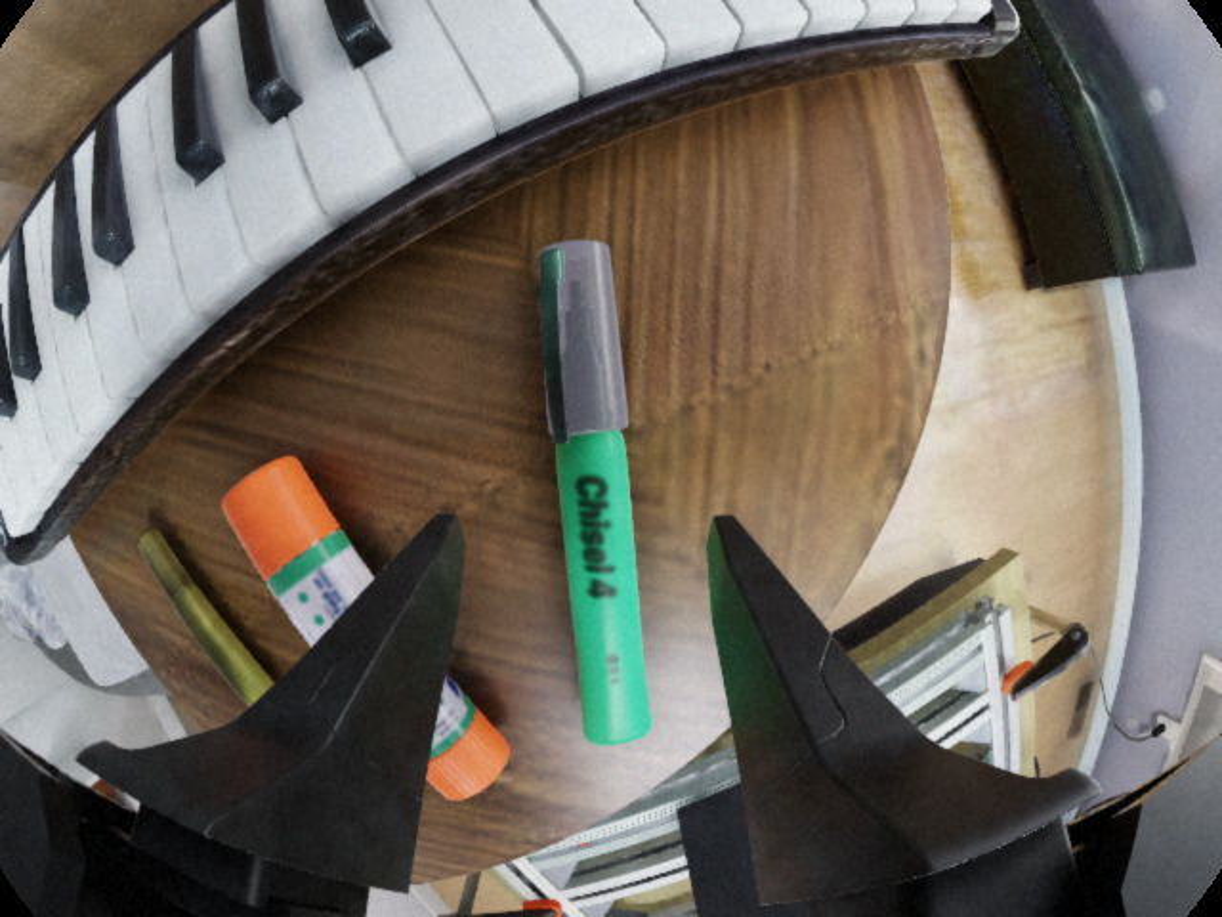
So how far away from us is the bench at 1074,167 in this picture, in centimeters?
70.6
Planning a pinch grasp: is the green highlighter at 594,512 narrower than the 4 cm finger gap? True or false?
True.
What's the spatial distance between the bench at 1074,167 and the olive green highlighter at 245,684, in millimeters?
1564
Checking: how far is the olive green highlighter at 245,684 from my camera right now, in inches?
4.7
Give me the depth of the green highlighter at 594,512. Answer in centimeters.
11.1
